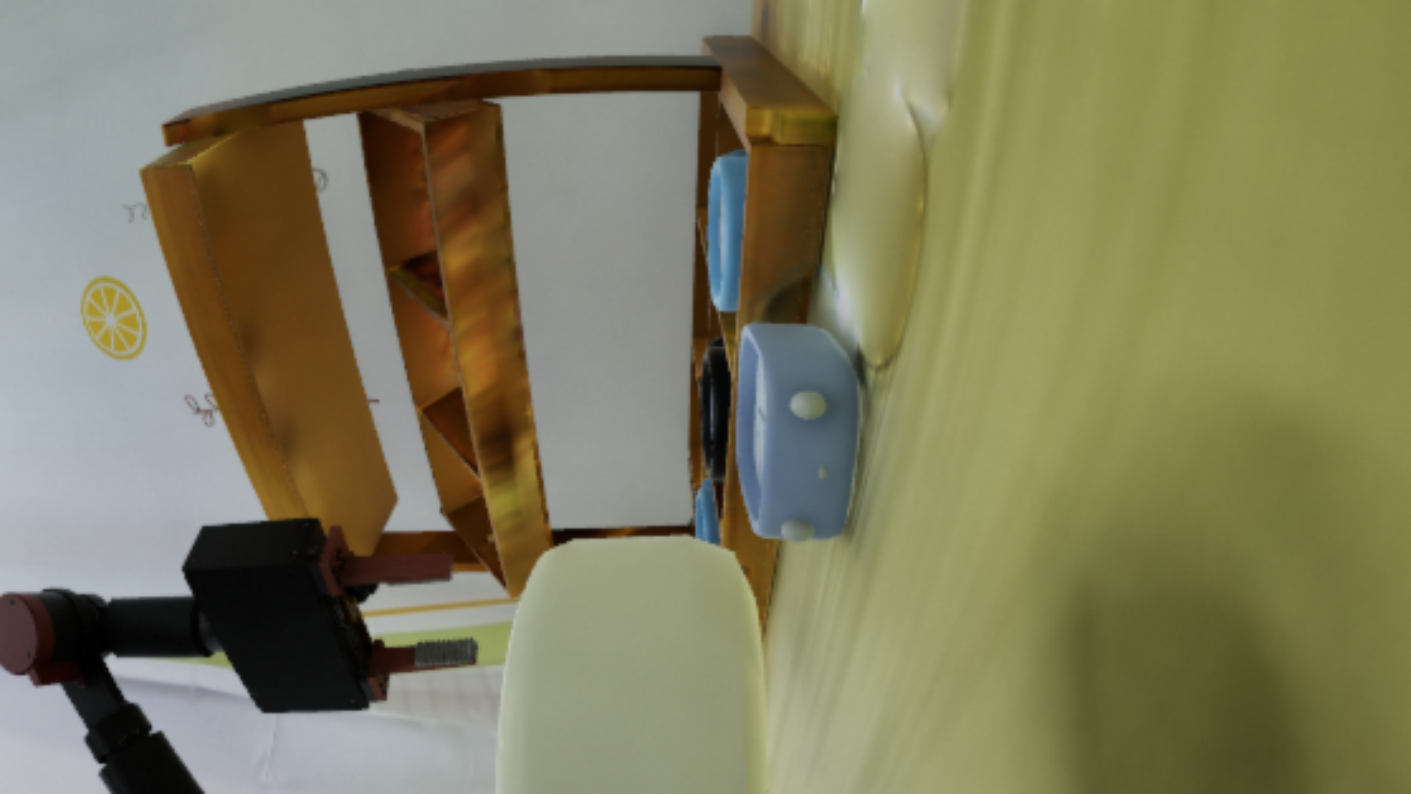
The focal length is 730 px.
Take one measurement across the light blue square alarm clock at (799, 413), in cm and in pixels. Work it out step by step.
Physical size ≈ 9.7 cm
Opposite edges: (799, 324), (799, 541)
Size in pixels = 541 - 324 = 217 px
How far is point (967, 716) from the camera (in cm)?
19.3
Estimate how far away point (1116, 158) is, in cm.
11.8
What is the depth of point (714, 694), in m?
0.079
